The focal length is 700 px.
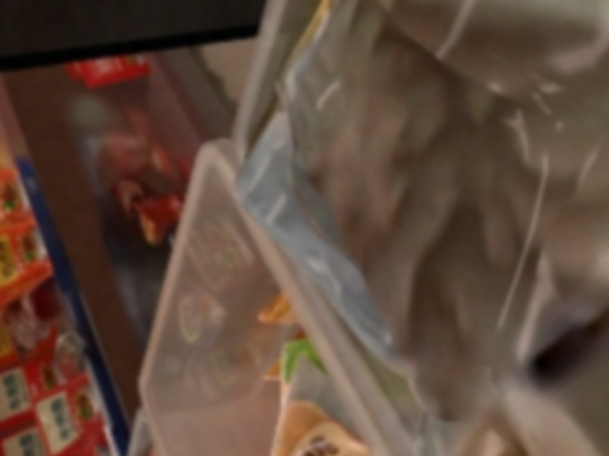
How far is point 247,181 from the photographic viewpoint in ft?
0.884

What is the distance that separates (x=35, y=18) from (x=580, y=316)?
0.514 meters

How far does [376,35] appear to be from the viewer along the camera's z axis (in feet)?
0.661

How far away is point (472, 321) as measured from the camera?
0.563 ft

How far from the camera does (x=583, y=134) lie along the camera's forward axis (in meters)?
0.141

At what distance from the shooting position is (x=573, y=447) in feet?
0.508

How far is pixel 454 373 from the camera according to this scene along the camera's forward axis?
0.178 m

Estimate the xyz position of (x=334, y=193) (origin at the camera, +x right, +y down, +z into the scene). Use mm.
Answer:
(9, -12, 240)

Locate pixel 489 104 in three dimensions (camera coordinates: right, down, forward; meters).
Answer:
(0.040, -0.027, 0.159)

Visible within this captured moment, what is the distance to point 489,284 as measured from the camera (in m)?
0.164

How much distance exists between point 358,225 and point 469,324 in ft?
0.209

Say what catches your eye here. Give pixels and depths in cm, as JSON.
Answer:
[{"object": "plastic snack bag", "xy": [452, 274], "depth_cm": 18.4}]

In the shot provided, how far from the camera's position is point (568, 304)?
14.8 cm

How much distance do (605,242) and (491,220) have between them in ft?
0.089
